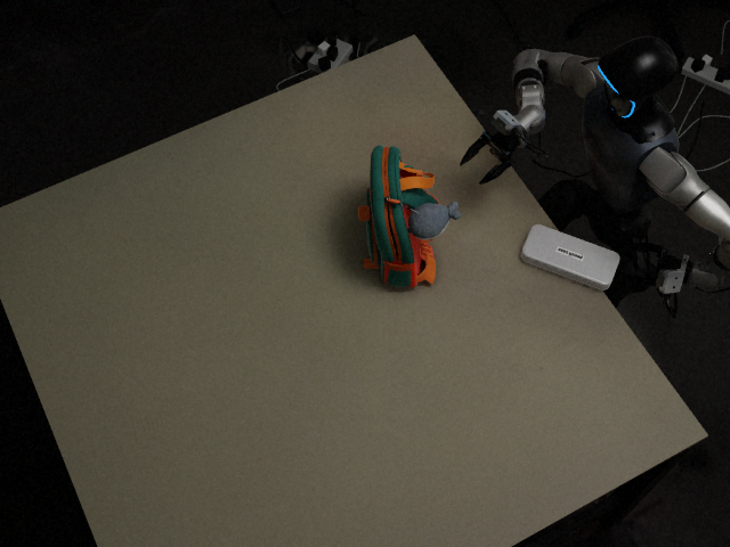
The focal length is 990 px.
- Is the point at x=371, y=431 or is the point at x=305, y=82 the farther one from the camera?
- the point at x=305, y=82
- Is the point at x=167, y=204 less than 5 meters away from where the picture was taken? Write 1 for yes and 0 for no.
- 1
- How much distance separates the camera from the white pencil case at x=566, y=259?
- approx. 2.14 meters
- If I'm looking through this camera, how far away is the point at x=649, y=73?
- approx. 1.80 meters
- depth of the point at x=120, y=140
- approx. 3.28 meters
